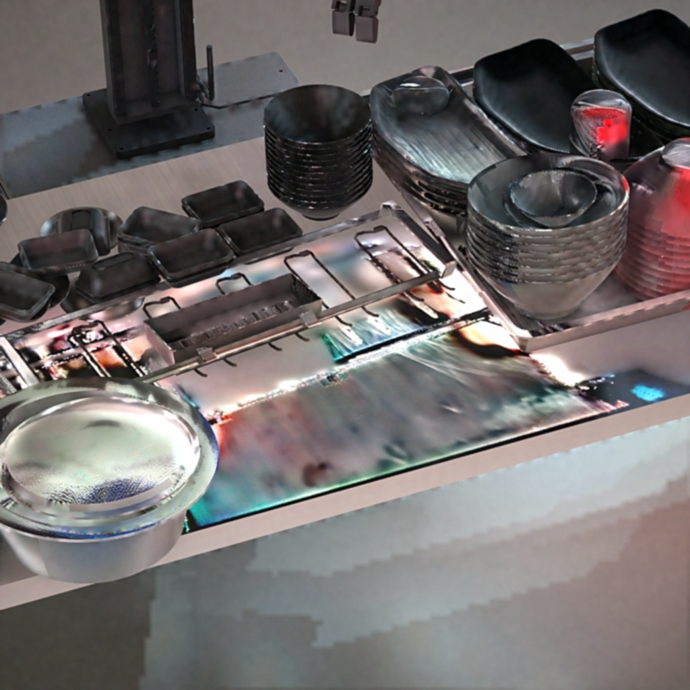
Prompt: The black rectangular dish located at (118, 275): how long (centimetres)? Reply in plain English.
Response: 9 centimetres.

Prompt: Tell me the distance from the viewpoint to the dish located at (227, 200). (in centimetres) Reply in plain English.
Response: 334 centimetres.

